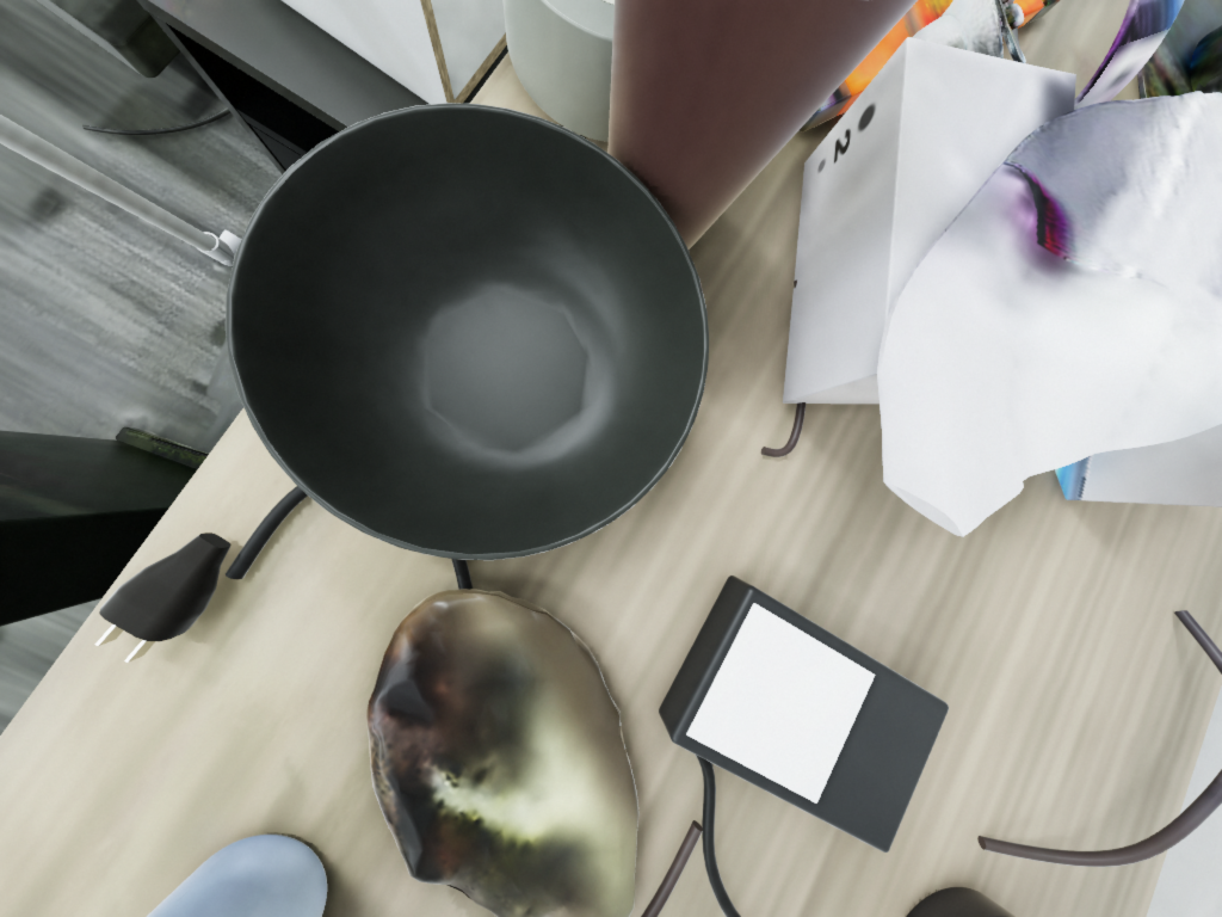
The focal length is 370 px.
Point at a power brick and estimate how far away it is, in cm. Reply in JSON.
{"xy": [792, 682], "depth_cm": 18.7}
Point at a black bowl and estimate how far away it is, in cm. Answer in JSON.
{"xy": [491, 398], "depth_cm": 19.0}
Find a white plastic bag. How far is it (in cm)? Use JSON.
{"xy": [986, 332], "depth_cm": 14.8}
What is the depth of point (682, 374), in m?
0.164
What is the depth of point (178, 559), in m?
0.154
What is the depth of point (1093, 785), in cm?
24.8
